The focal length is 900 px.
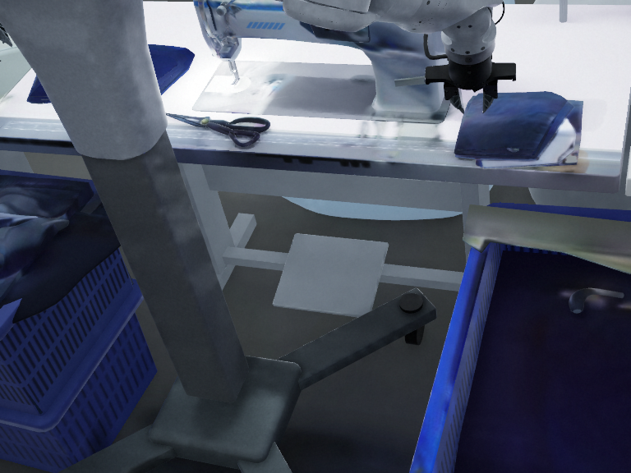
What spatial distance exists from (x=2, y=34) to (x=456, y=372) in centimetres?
116.6

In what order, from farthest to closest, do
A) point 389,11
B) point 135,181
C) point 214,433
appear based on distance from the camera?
point 214,433 > point 135,181 > point 389,11

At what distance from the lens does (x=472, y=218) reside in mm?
1629

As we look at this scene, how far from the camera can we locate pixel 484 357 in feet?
4.980

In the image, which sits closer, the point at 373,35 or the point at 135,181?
the point at 135,181

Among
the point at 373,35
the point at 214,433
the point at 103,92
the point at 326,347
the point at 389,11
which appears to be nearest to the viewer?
the point at 389,11

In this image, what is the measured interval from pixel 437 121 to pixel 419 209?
819 mm

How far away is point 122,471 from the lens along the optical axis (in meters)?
1.922

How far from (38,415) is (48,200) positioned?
44.5cm

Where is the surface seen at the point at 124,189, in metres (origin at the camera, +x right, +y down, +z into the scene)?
(-0.322, -0.080, 1.521)

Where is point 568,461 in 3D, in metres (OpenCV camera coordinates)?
(0.386, 0.344, 1.375)

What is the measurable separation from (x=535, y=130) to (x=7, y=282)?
1.014 meters

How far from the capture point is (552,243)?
1553 millimetres

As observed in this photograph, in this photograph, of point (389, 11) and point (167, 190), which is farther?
point (167, 190)

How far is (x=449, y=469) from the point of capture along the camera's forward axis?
1383 millimetres

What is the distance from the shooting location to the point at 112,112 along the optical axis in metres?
1.387

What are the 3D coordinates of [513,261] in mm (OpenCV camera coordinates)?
(366, 46, 1661)

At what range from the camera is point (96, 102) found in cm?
137.8

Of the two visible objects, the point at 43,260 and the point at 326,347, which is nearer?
the point at 43,260

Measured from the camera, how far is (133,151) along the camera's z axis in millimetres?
1443

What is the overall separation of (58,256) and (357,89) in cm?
67.0

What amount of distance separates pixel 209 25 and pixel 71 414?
892 mm

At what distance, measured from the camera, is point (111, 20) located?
127.6 cm
